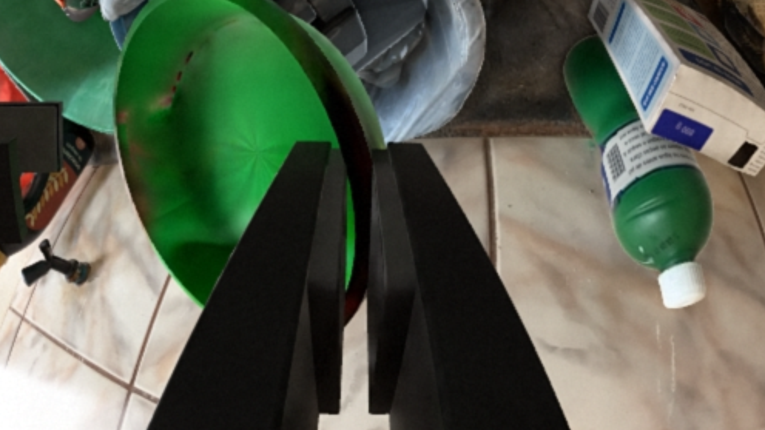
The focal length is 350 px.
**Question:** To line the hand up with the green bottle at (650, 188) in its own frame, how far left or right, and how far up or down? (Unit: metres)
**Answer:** 0.186 metres to the right and 0.035 metres down

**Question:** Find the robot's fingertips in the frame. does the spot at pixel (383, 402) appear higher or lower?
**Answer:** lower

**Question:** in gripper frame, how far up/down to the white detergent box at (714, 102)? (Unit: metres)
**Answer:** 0.030 metres up

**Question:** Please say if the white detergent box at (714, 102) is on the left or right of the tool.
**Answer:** right

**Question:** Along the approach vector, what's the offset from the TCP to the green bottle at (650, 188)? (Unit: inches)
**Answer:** 3.6 inches

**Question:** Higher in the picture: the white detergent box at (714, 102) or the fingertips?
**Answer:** the white detergent box at (714, 102)

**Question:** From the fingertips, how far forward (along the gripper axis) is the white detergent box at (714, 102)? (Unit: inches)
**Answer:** 3.5 inches

